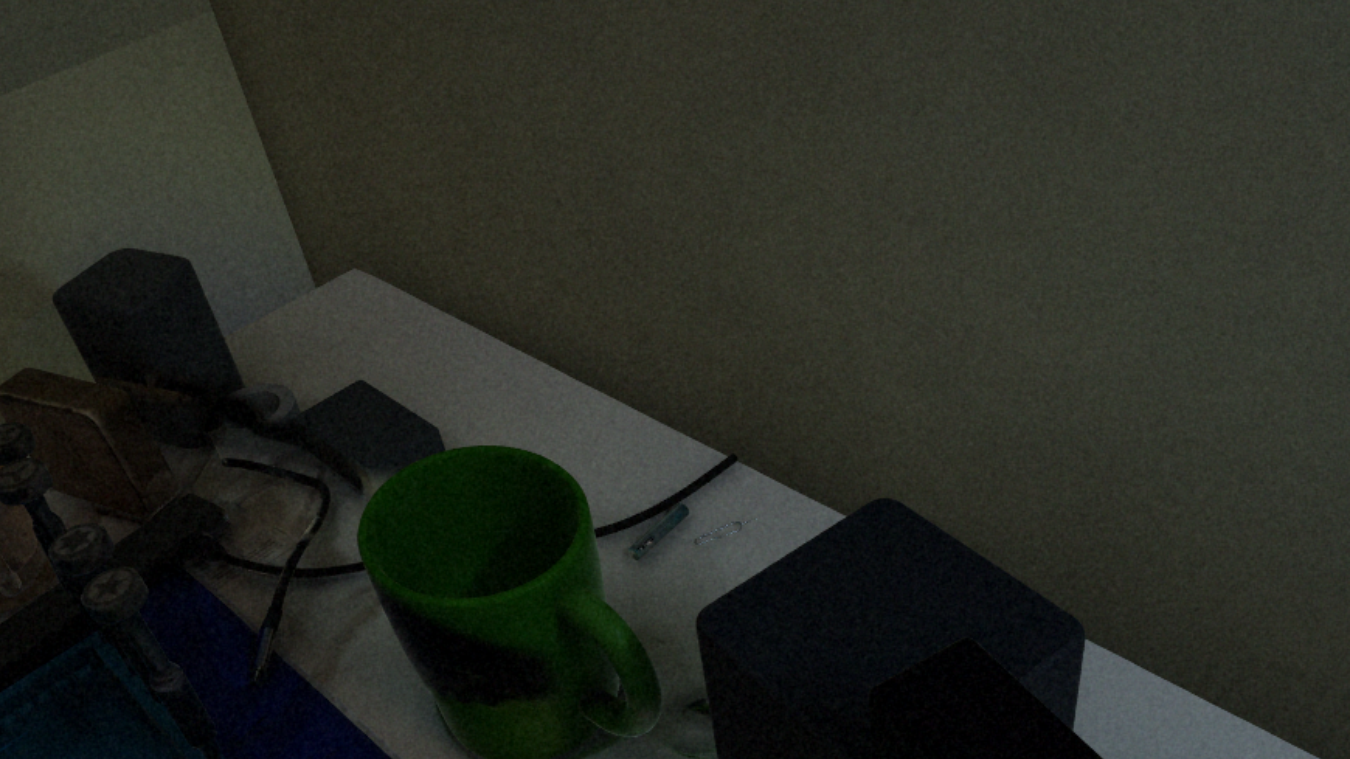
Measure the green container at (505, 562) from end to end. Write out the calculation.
Actual size ≈ 12.8 cm
Opposite edges: (443, 451), (563, 752)
Size in the image = √((563 - 443)² + (752 - 451)²) = 324 px
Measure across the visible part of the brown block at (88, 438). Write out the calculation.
Actual size ≈ 9.1 cm
Opposite edges: (43, 371), (141, 518)
Size in the image = √((141 - 43)² + (518 - 371)²) = 177 px
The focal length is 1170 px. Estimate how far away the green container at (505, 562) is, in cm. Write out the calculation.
Depth = focal length × actual size / size in the image = 1170 × 12.8 / 324 = 46.2 cm
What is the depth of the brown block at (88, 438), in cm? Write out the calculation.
Depth = focal length × actual size / size in the image = 1170 × 9.1 / 177 = 60.2 cm
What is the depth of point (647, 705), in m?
0.413
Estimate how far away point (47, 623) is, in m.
0.545
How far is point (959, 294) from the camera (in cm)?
46.4
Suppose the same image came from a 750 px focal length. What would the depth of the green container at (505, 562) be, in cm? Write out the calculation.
Depth = focal length × actual size / size in the image = 750 × 12.8 / 324 = 29.6 cm
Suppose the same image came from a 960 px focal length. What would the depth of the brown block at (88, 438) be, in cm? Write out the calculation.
Depth = focal length × actual size / size in the image = 960 × 9.1 / 177 = 49.4 cm
